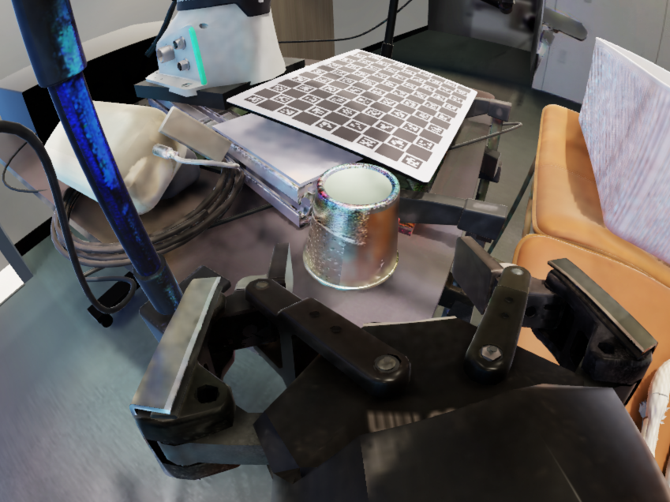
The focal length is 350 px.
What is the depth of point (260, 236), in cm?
28.9
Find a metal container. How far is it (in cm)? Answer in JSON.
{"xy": [346, 246], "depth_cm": 22.1}
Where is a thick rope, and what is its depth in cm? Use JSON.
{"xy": [656, 380], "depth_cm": 13.4}
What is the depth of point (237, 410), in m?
0.076
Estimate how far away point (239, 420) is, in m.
0.073
